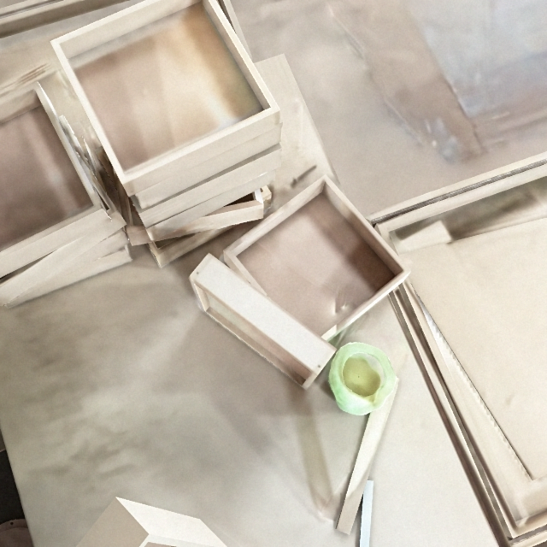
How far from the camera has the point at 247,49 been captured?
115.6 centimetres

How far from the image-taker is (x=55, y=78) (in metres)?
1.20

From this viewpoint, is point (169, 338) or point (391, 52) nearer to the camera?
point (169, 338)

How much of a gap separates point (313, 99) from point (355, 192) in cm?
31.9

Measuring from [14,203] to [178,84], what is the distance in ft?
0.88

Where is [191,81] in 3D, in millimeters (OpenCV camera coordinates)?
(-100, -233, 813)

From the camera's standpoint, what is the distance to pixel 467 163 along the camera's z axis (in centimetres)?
196.7

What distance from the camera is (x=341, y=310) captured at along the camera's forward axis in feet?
3.34

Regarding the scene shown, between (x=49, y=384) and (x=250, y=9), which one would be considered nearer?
(x=49, y=384)

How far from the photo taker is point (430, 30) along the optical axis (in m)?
2.08

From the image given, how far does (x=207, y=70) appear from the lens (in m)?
0.82

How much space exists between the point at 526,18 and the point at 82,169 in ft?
5.75

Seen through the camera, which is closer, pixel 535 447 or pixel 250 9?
pixel 535 447

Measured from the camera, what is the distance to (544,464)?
3.313ft

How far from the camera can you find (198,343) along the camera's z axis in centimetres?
102.0

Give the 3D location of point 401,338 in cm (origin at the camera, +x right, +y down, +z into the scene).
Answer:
(19.6, 9.9, 102.8)

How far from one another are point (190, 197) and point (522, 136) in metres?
1.45

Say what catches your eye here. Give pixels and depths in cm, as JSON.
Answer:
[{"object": "flat wooden stick", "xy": [357, 482], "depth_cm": 96.6}, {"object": "wooden box", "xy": [239, 302], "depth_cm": 83.0}]
